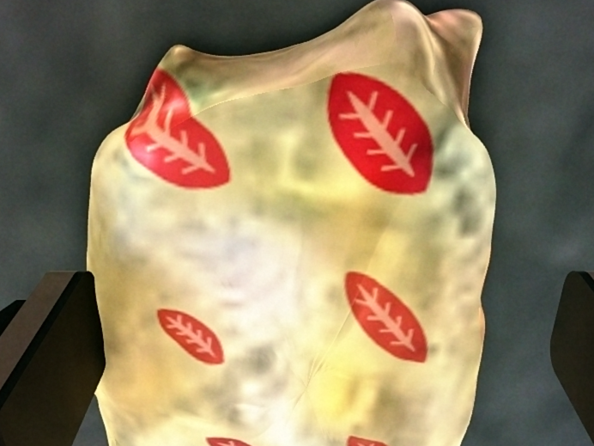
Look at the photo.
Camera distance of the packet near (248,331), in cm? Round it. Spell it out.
Eleven centimetres

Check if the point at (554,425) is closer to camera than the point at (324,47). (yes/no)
No

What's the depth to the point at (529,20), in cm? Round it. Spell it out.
Eleven centimetres

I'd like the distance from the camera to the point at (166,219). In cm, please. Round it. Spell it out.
Ten centimetres

